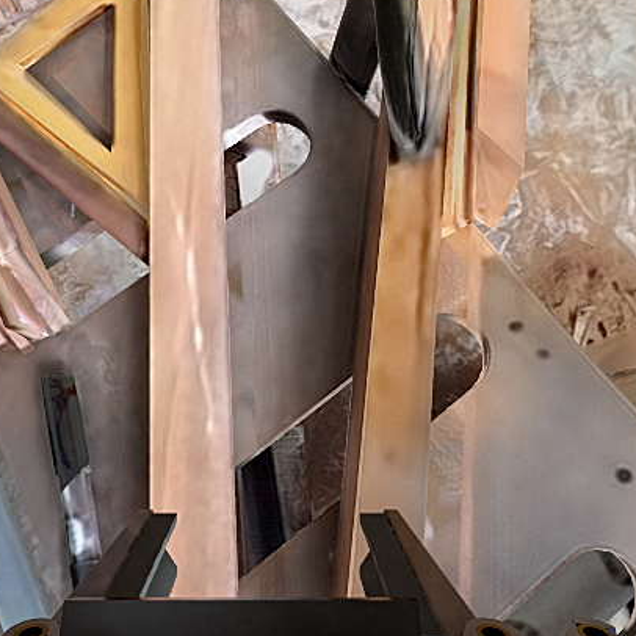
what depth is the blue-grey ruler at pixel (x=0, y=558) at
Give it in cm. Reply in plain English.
Measured from the camera, the blue-grey ruler at pixel (x=0, y=558) is 24.5 centimetres away.
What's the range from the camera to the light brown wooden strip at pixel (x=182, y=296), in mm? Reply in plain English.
From the viewpoint of this photo, the light brown wooden strip at pixel (x=182, y=296) is 249 millimetres away.
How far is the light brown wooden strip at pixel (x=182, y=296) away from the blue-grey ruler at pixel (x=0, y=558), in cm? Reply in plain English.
The 3D distance between the light brown wooden strip at pixel (x=182, y=296) and the blue-grey ruler at pixel (x=0, y=558) comes to 14.6 centimetres.
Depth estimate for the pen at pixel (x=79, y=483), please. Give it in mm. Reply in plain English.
The camera is separated from the pen at pixel (x=79, y=483) by 247 millimetres.
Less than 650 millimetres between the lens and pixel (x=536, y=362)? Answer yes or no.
yes
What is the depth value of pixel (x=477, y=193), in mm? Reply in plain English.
The camera sees pixel (x=477, y=193) at a depth of 290 millimetres.
